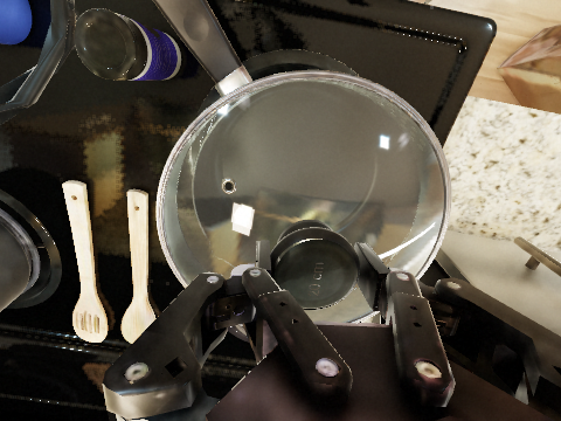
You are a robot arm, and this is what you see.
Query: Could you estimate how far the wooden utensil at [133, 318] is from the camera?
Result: about 433 mm
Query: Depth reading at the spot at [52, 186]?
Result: about 341 mm
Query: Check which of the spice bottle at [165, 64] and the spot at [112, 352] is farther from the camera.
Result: the spot at [112, 352]
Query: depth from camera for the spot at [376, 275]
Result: about 134 mm
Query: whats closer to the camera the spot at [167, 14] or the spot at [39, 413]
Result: the spot at [167, 14]
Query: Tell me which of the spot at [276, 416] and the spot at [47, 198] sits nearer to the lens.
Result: the spot at [276, 416]
